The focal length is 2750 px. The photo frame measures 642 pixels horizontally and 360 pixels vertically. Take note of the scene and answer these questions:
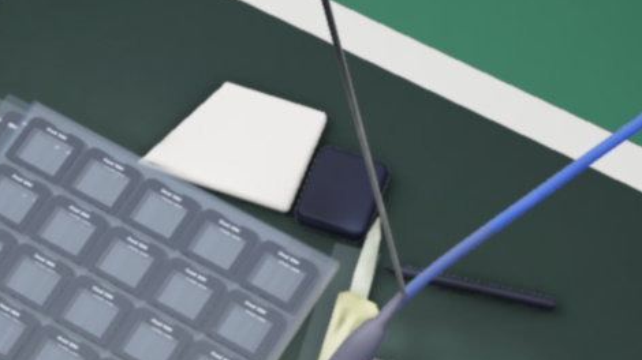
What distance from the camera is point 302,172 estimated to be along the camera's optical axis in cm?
217.0

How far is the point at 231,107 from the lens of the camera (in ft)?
7.199

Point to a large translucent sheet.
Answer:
(82, 250)

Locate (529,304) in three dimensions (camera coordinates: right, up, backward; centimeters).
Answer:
(16.0, -9.6, -211.8)

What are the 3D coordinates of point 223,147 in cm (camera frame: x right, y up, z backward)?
(-7.7, 2.5, -217.8)

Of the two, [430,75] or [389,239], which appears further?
[430,75]

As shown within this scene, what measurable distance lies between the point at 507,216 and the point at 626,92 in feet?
1.168

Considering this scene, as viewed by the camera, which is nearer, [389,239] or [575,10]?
[389,239]

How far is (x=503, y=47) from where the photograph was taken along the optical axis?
2.228 meters

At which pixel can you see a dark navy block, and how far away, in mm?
(340,198), 2149 mm

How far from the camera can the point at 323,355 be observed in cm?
209.6

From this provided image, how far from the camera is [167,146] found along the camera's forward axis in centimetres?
218.0

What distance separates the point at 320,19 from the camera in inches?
88.30

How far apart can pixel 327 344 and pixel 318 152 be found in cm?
16.4

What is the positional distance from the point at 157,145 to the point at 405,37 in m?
0.223

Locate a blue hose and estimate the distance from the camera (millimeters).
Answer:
(481,236), 1894 millimeters

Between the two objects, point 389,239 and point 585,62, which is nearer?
point 389,239

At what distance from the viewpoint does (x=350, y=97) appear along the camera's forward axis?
4.794ft

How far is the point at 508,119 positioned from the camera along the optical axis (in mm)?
2197

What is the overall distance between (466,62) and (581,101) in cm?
9.8
